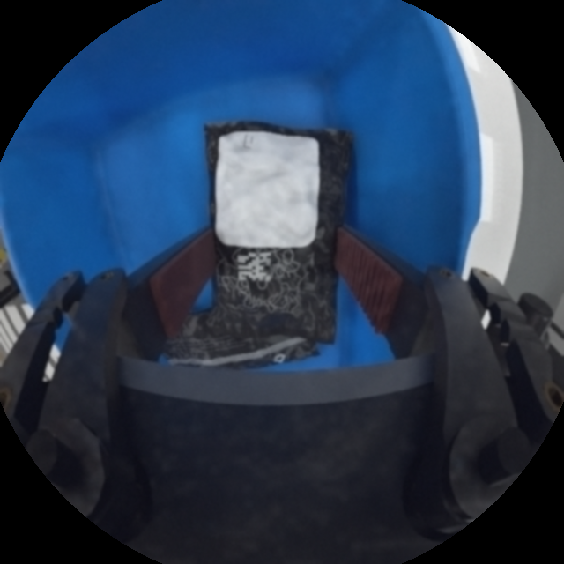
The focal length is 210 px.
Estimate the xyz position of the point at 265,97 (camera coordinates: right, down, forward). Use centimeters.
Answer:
(-1.0, -11.2, 9.4)

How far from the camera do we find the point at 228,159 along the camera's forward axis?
88mm

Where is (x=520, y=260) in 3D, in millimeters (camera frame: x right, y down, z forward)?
(1683, -152, 789)

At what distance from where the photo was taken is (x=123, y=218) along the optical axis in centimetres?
12.2

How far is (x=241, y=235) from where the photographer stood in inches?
3.91

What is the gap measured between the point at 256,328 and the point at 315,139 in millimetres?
117

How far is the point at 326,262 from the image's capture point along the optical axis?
0.111 metres

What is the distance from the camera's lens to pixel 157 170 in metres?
0.110

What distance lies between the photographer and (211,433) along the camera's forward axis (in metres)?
0.017

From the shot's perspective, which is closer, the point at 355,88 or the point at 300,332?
the point at 355,88

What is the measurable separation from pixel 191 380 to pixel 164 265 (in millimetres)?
49

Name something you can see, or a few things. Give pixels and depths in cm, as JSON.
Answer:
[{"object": "black packet", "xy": [251, 201], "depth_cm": 9.3}]

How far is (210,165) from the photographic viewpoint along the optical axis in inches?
3.60

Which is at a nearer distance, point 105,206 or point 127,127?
point 127,127

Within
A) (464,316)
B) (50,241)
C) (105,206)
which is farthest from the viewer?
(105,206)

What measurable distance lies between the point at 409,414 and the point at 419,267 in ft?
0.264

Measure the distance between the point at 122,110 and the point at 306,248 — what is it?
0.145 meters

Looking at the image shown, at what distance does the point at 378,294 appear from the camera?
6.2 centimetres
